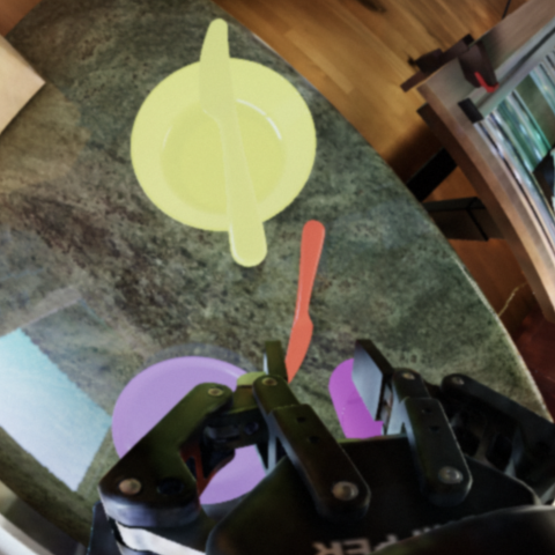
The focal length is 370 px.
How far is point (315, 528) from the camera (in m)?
0.068
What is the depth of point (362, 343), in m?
0.161
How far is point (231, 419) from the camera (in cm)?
11.7
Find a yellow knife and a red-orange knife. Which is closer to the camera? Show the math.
Yellow knife: at (215, 94), depth ≈ 20.6 cm
Red-orange knife: at (312, 253), depth ≈ 36.1 cm
Depths: 20.6 < 36.1
Answer: yellow knife
